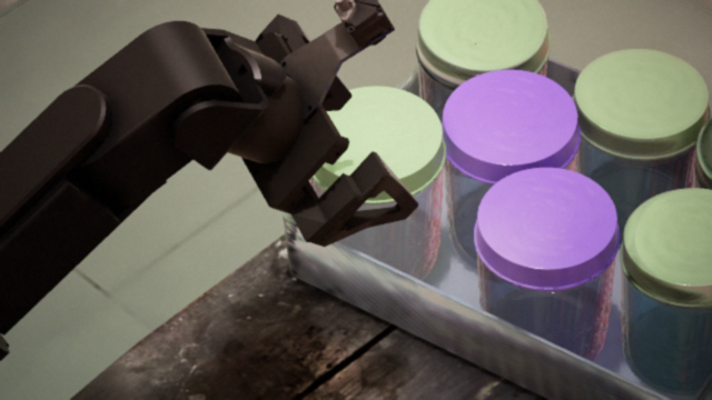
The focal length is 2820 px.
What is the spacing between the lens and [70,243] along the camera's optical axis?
1.704m

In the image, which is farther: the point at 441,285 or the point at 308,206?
the point at 441,285

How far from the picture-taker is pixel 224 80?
5.500ft

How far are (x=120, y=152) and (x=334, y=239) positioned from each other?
0.158 metres

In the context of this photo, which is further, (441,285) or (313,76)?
(441,285)

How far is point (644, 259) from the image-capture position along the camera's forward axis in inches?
72.81

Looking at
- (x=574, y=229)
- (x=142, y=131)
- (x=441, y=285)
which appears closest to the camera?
(x=142, y=131)

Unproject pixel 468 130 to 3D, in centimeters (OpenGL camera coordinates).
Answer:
(7.7, 4.8, -193.0)

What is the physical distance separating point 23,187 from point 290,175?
0.557 ft

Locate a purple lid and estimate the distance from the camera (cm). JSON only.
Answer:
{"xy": [571, 239], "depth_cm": 185.8}

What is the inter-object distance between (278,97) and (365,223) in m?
0.106

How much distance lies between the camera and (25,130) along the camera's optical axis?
1.691 metres

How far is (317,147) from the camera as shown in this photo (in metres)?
1.728

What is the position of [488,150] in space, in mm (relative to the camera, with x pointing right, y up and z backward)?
(90, 34, -1916)

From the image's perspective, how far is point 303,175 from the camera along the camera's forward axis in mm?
1731

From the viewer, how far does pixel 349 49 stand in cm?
172.9

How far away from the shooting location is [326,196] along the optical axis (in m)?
1.746

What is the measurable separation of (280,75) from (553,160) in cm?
26.8
